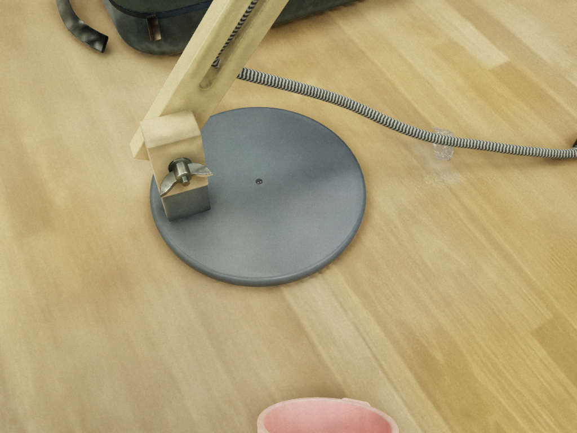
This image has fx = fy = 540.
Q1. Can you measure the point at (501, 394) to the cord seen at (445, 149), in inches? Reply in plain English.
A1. I get 6.6 inches.

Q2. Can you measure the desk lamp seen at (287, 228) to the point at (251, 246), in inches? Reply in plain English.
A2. I get 1.1 inches.

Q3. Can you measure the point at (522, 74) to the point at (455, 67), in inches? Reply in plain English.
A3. I get 2.2 inches.

